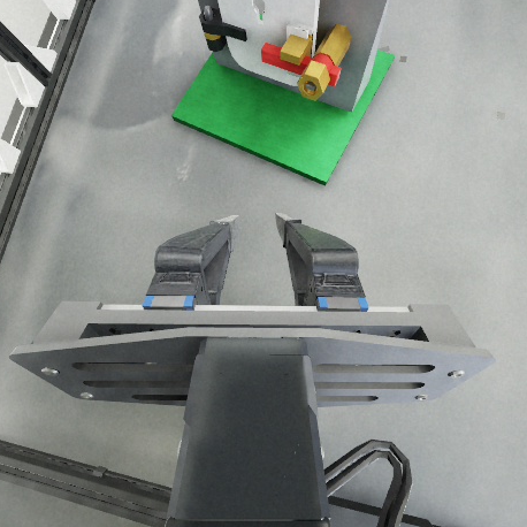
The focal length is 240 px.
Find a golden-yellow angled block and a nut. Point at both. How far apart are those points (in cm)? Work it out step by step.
Golden-yellow angled block: pixel (297, 44), depth: about 19.2 cm
Nut: pixel (312, 73), depth: about 18.8 cm
Gap across the image: about 2.8 cm
Depth gap = 19.2 - 18.8 = 0.4 cm
Distance = sqrt(gap across the image^2 + depth gap^2) = sqrt(2.8^2 + 0.4^2) = 2.8 cm
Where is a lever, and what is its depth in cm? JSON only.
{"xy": [270, 55], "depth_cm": 20.3}
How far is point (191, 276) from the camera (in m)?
0.101
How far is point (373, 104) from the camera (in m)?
0.270
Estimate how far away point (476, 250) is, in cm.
23.1
